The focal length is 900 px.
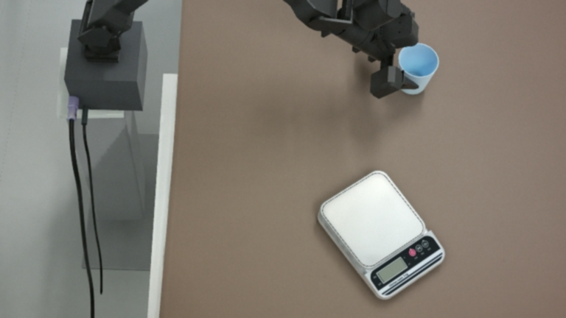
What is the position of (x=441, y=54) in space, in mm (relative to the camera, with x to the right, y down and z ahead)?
(317, -209, 1800)

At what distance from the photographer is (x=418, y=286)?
62.50 inches

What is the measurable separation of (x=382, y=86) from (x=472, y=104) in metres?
0.234

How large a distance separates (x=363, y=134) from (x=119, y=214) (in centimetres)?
89.8

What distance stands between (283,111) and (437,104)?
299 millimetres

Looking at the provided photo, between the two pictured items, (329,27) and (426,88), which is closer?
(329,27)

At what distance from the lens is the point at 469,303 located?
1577mm

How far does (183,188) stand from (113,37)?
0.319 meters

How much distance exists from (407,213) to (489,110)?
11.69 inches

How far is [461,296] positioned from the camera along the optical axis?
1.583 m

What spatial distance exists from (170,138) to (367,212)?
39.6cm

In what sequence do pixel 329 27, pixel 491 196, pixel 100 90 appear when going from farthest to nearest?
pixel 100 90, pixel 491 196, pixel 329 27

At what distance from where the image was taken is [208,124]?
170.9 cm

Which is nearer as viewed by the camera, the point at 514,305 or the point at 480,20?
the point at 514,305

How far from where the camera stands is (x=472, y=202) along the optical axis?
5.452 feet

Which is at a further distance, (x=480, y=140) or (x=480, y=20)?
(x=480, y=20)

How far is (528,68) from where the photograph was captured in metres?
1.793

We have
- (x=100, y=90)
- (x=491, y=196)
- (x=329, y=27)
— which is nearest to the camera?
(x=329, y=27)

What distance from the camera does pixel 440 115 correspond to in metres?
1.738

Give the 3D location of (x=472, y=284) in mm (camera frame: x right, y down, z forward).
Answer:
(334, 222, 1593)

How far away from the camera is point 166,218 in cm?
162.7

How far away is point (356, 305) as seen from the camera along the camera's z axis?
1.568 metres

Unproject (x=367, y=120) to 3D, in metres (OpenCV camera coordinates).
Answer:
(0.162, -0.074, 1.728)
